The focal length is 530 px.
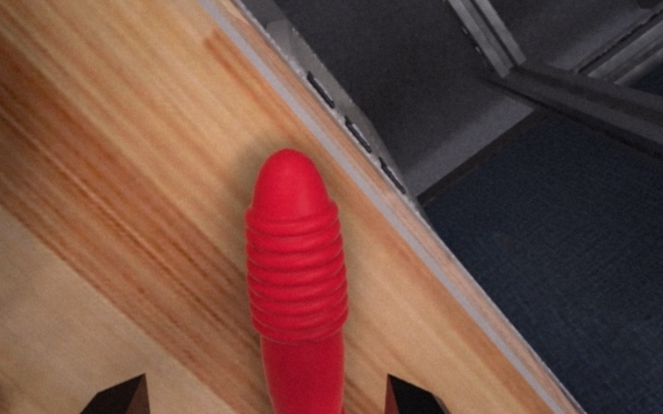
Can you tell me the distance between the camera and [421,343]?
0.144m

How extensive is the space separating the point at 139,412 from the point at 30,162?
66 mm

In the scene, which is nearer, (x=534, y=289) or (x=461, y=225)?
(x=534, y=289)

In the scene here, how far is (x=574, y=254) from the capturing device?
474 mm

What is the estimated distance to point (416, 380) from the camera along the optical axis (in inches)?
5.87

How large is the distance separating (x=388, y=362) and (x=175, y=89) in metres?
0.091

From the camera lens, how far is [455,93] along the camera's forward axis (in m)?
0.865

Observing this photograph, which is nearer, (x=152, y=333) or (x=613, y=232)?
(x=152, y=333)

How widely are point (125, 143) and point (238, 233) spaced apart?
3.4cm

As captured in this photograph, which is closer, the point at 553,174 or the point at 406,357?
the point at 406,357

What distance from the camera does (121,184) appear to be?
12.3 centimetres

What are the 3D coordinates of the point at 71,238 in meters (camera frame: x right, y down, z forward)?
(-0.065, 0.008, 0.127)

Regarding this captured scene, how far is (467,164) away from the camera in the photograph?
731 mm

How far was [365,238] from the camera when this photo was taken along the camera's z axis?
0.132m

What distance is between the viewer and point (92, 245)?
0.422ft

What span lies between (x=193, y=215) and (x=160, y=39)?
4.2 centimetres

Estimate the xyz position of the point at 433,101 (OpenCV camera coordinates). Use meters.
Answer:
(0.165, -0.173, 0.868)
